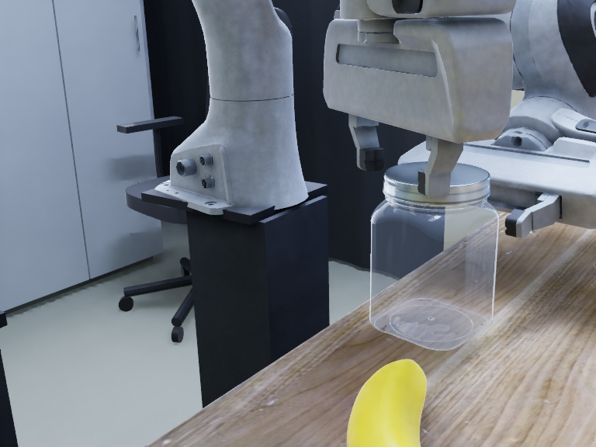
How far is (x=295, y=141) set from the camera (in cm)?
90.9

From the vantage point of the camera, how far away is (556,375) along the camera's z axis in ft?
1.620

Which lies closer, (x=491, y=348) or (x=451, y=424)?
(x=451, y=424)

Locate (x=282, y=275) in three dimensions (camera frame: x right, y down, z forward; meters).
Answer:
(-0.021, 0.069, 0.906)

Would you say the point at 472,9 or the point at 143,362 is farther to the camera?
the point at 143,362

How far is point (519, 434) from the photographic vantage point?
0.428 m

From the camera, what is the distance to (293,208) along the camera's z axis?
2.994 feet

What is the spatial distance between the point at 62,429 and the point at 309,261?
1.301 m

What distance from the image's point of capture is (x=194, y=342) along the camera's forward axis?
94.37 inches

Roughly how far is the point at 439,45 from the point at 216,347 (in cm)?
66.7

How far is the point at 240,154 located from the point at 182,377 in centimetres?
146.2

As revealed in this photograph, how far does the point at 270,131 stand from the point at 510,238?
32.1 centimetres

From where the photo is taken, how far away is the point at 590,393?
0.470 m

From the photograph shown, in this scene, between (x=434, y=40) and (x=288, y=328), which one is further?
(x=288, y=328)

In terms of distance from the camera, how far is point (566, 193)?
55.8cm

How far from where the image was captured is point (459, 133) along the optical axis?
1.374ft

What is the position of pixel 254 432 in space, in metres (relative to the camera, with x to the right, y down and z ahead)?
(-0.028, 0.134, 0.438)
